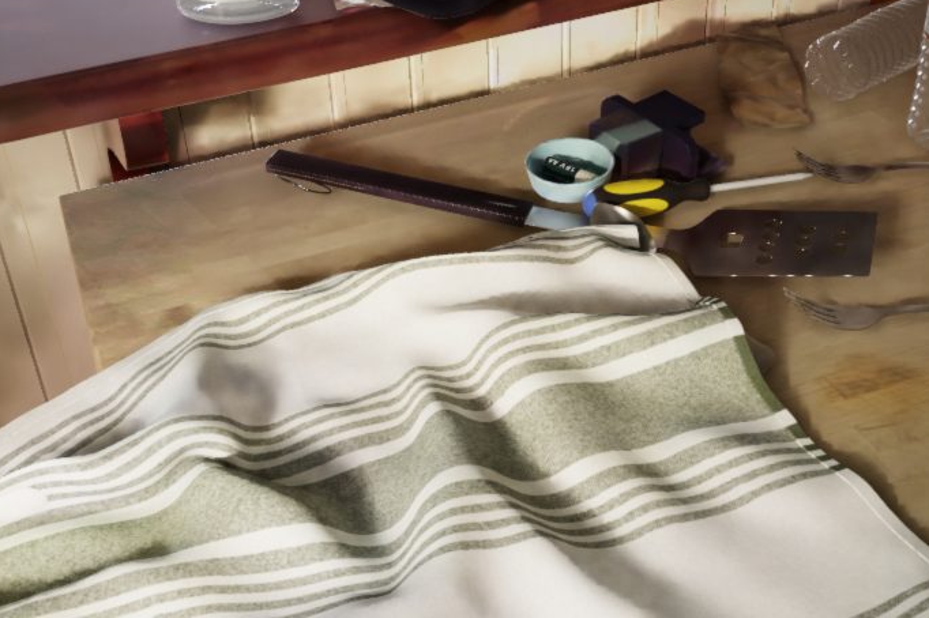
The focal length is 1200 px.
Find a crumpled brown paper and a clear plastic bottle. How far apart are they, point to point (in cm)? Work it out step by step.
Crumpled brown paper: pixel (759, 83), depth ≈ 110.7 cm
Clear plastic bottle: pixel (856, 44), depth ≈ 104.1 cm
Offset in the image plane ≈ 6.9 cm
Depth offset = 110.7 - 104.1 = 6.6 cm
Straight-line distance = √(offset in the image plane² + depth offset²) = √(6.9² + 6.6²) = 9.5 cm
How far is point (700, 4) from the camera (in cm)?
124.0
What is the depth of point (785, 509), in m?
0.677
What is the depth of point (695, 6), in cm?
123.8
